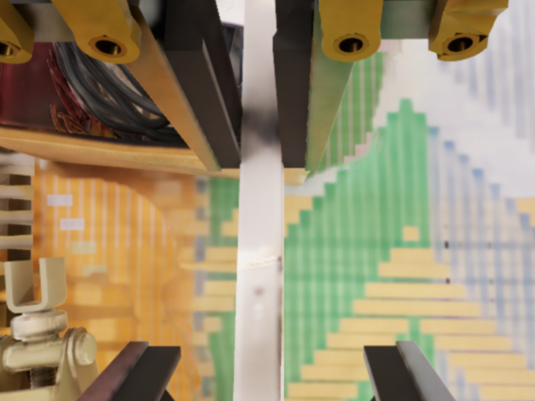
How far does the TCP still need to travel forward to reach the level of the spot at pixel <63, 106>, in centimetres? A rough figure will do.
~14 cm

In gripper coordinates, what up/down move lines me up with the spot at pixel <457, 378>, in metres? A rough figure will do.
Down 0.10 m

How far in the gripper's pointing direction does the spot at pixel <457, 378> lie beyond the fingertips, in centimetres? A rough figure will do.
~17 cm

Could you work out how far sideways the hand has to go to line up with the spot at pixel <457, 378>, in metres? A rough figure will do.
Right 0.11 m

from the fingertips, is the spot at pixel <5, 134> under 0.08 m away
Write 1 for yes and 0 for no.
0

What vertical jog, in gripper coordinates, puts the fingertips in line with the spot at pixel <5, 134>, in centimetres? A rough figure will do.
Up 6 cm

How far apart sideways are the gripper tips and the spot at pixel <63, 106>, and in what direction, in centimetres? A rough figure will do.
Left 12 cm

